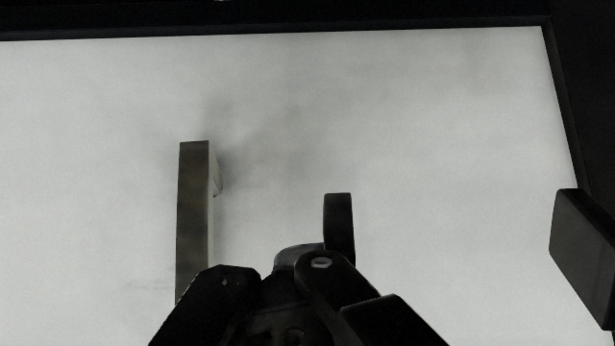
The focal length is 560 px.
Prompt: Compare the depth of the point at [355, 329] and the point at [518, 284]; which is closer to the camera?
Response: the point at [355, 329]

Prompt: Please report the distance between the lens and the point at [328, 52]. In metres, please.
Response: around 0.276 m

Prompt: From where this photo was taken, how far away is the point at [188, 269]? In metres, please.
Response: around 0.200 m

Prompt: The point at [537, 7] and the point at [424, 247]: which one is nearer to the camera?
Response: the point at [424, 247]

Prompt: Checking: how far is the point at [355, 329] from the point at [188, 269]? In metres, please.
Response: around 0.120 m

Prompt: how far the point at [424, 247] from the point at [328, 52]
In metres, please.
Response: around 0.106 m

